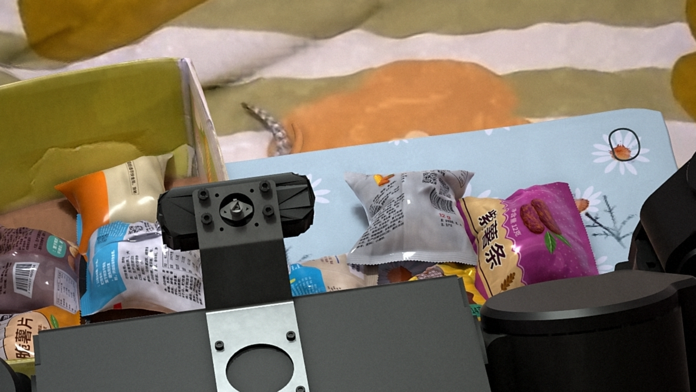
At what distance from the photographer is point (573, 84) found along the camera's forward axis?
2.705 metres

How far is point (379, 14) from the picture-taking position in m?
2.807

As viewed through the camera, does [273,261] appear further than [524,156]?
No

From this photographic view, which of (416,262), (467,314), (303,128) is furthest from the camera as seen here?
(303,128)

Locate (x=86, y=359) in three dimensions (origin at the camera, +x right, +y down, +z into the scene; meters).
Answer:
(-0.154, 0.096, 1.557)

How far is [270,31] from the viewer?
2.747 metres

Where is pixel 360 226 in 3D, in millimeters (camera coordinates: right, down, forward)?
(11, 27, 2343)

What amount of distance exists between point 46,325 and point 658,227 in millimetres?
526

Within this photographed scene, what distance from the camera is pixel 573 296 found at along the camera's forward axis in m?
1.589

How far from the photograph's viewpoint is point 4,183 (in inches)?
91.97

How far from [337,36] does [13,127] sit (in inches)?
21.70

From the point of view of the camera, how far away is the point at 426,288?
62.46 inches

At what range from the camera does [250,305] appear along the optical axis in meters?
1.577

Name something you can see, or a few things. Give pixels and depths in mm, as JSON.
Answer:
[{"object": "grey white snack bag", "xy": [418, 233], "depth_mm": 2256}]

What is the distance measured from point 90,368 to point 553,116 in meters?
1.197

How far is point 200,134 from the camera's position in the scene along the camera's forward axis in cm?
230.8

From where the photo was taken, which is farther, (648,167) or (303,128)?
(303,128)

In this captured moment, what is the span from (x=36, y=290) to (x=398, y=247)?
0.309 m
